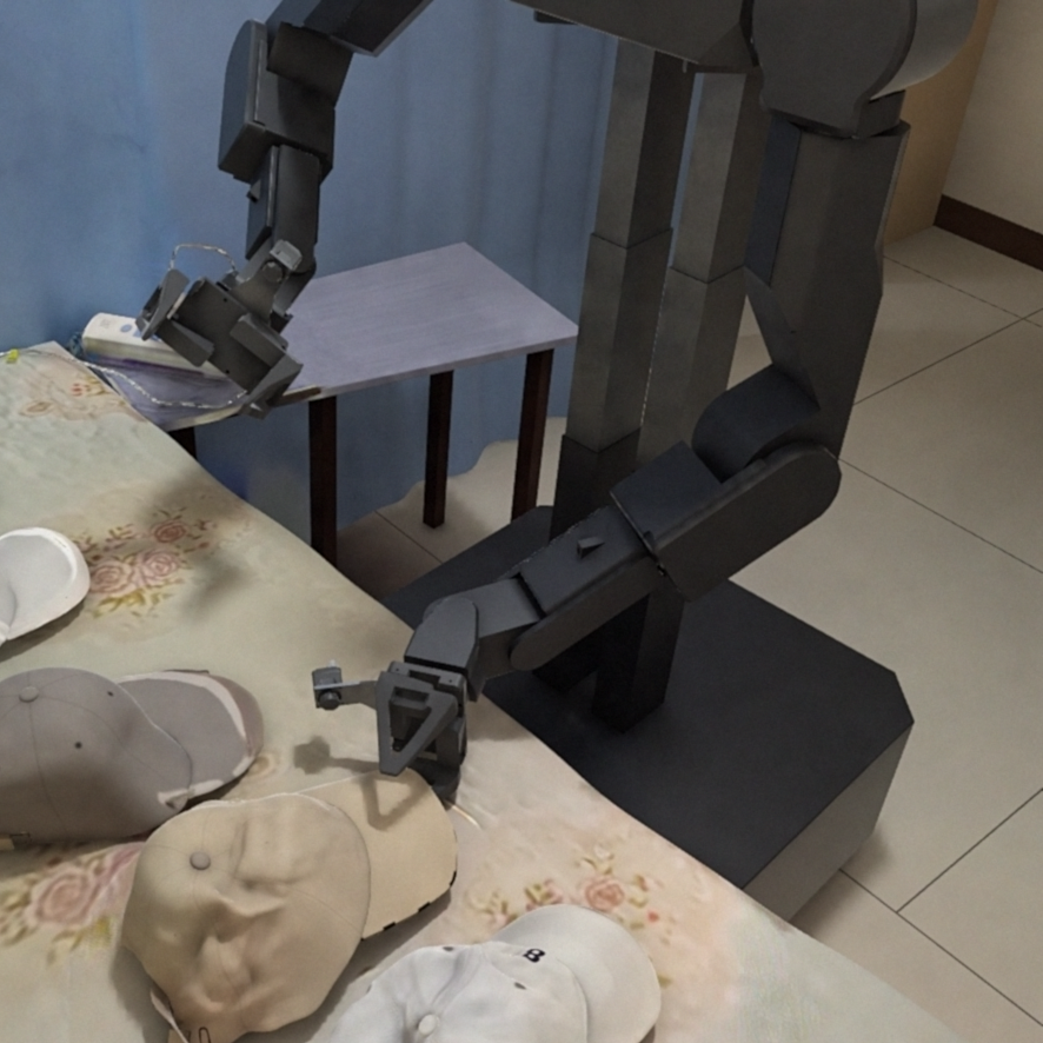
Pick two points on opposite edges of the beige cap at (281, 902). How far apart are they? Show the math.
True span ~ 16.1 cm
Edges: (195, 806), (342, 969)
Apparent span = sqrt((342 - 195)**2 + (969 - 806)**2) = 219 px
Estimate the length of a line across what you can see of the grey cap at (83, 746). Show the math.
True span ~ 14.1 cm
Edges: (76, 667), (93, 841)
Apparent span = sqrt((93 - 76)**2 + (841 - 667)**2) = 175 px
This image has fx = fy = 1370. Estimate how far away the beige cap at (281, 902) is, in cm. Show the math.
Distance = focal length * true span / apparent span = 1370 * 16.1 / 219 = 100.7 cm
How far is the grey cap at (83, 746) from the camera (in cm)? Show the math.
Distance = focal length * true span / apparent span = 1370 * 14.1 / 175 = 110.4 cm
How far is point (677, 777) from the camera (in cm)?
157.6
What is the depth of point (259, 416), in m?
1.268
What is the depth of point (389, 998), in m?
0.910
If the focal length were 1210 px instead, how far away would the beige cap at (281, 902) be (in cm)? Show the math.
Distance = focal length * true span / apparent span = 1210 * 16.1 / 219 = 89.0 cm
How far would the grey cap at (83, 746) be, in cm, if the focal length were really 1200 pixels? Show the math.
Distance = focal length * true span / apparent span = 1200 * 14.1 / 175 = 96.7 cm
